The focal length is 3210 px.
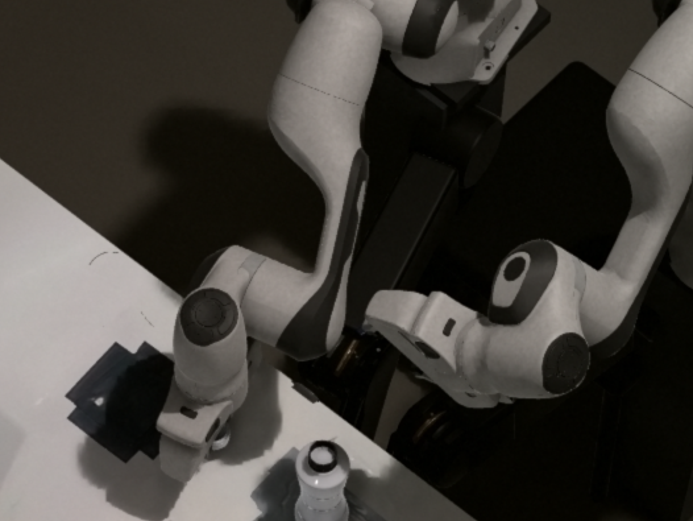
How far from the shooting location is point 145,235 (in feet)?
16.689

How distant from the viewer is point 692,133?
361.8cm

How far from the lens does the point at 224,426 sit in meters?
4.026

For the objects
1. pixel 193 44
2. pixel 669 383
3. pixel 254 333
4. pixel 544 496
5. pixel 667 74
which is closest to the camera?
pixel 667 74

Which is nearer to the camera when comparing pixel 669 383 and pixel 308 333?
pixel 308 333

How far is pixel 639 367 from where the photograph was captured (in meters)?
4.535

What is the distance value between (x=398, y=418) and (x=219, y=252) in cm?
112.7

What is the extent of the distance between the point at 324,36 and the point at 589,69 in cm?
107.4

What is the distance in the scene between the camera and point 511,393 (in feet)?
11.875

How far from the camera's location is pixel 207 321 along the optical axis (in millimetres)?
3761

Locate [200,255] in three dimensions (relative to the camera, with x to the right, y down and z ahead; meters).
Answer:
(-0.230, -0.008, 5.070)

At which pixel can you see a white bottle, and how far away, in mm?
(311, 512), 3923 mm

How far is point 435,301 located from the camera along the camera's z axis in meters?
3.657

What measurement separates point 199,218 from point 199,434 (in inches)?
50.58

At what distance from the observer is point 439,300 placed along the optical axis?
365.8 cm

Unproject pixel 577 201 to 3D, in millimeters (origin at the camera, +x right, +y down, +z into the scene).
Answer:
(336, -86, 4672)

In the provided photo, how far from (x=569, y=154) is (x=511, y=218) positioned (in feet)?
0.463

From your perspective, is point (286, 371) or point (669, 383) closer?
point (669, 383)
